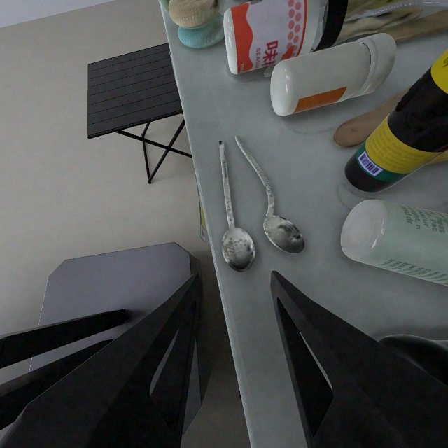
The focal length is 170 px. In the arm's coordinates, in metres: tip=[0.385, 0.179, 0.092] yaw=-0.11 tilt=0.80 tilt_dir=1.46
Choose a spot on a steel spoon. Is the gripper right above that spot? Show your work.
Steel spoon: pixel (294, 242)
Where the gripper would land: (235, 281)
Gap right in the image ≈ 0.058 m
Gap up in the image ≈ 0.033 m
Image right, in the arm's axes = (cos(yaw), sin(yaw)) = (cos(-0.11), sin(-0.11)) = (0.994, -0.110)
Image up, in the arm's axes = (-sin(yaw), cos(yaw)) = (0.110, 0.994)
Move = gap right * image right + gap up * image up = 0.058 * (0.994, -0.110) + 0.033 * (0.110, 0.994) = (0.061, 0.026) m
New position = tip + move = (0.385, 0.179) + (0.061, 0.026) = (0.446, 0.205) m
Length of the move = sqrt(0.061^2 + 0.026^2) = 0.066 m
Lined up (within 0.02 m)? 0.066 >= 0.02, so no
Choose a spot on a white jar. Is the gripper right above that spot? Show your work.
White jar: pixel (314, 81)
Where the gripper would land: (235, 281)
Gap right in the image ≈ 0.097 m
Gap up in the image ≈ 0.199 m
Image right, in the arm's axes = (cos(yaw), sin(yaw)) = (cos(-0.11), sin(-0.11)) = (0.994, -0.110)
Image up, in the arm's axes = (-sin(yaw), cos(yaw)) = (0.110, 0.994)
Move = gap right * image right + gap up * image up = 0.097 * (0.994, -0.110) + 0.199 * (0.110, 0.994) = (0.118, 0.187) m
New position = tip + move = (0.385, 0.179) + (0.118, 0.187) = (0.503, 0.366) m
Length of the move = sqrt(0.118^2 + 0.187^2) = 0.221 m
Lined up (within 0.02 m)? 0.221 >= 0.02, so no
